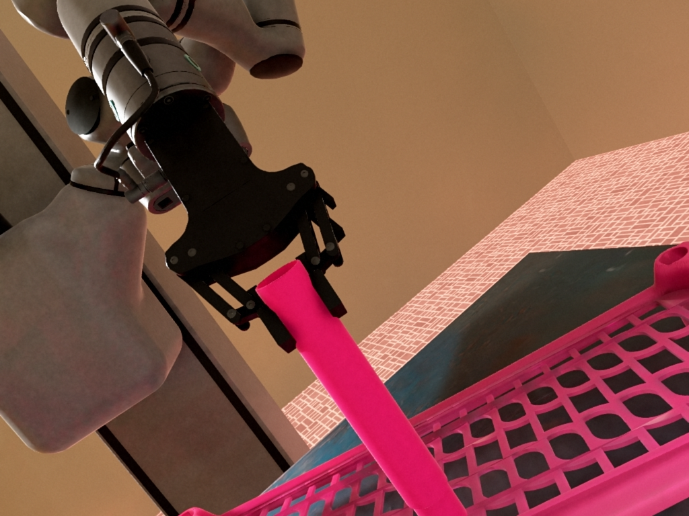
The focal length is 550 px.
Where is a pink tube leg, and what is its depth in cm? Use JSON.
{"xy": [331, 353], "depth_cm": 26.5}
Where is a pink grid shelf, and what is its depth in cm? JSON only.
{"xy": [663, 480], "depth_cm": 31.0}
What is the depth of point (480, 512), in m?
0.379
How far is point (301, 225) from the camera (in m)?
0.280
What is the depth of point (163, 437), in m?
0.892
